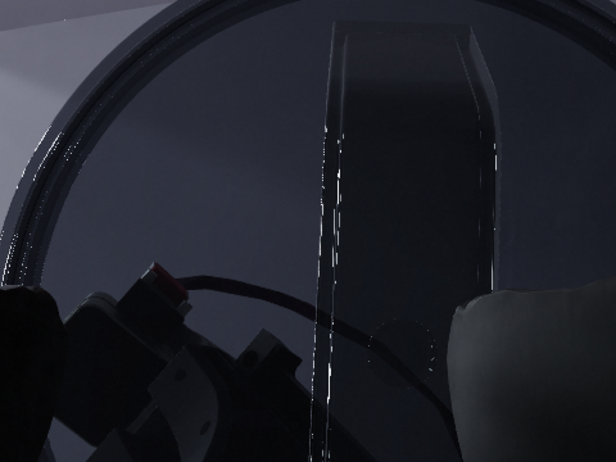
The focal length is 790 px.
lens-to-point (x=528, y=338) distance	2.8 inches
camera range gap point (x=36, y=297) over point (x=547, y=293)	0.9 inches
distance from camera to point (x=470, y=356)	3.6 inches
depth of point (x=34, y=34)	35.6 inches
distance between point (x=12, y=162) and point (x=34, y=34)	6.0 inches
